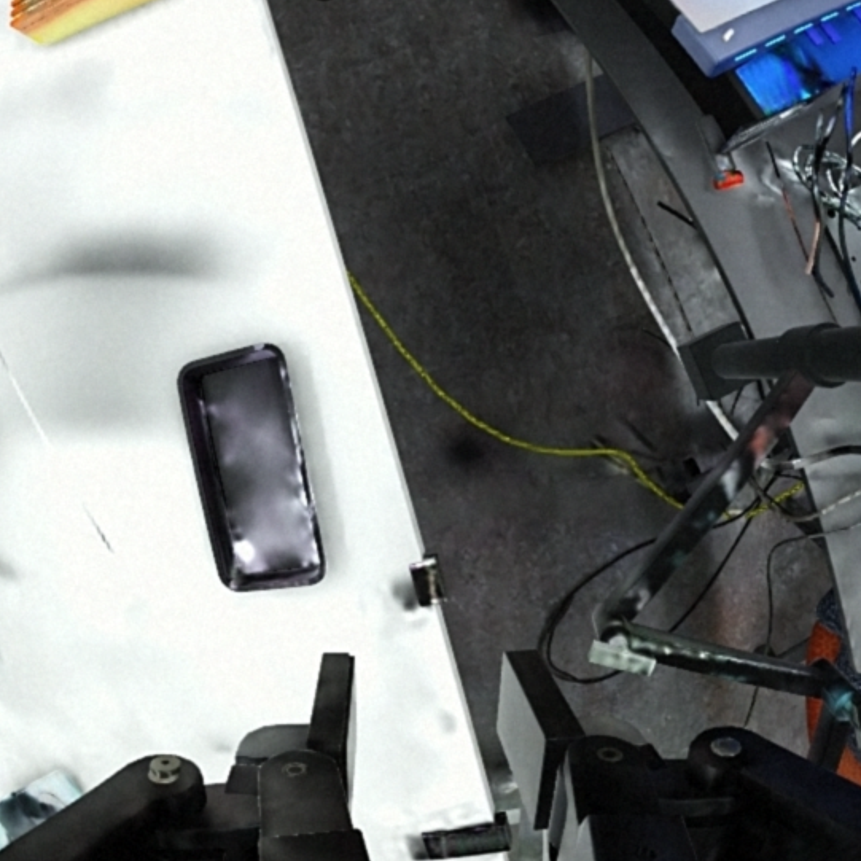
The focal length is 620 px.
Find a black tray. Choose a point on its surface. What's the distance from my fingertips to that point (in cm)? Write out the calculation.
Where the fingertips would meet: at (430, 691), depth ≈ 12.9 cm
Black tray: at (257, 530), depth ≈ 62.1 cm
Forward = object depth - fingertip depth = 62.1 - 12.9 = 49.2 cm
Right of the fingertips ≈ -13.5 cm
Down from the fingertips ≈ 2.4 cm
Total distance = √(forward² + right² + down²) = √(49.2² + (-13.5)² + 2.4²) = 51.1 cm
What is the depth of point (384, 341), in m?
1.36
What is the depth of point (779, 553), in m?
1.21
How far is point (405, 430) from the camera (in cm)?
137.3
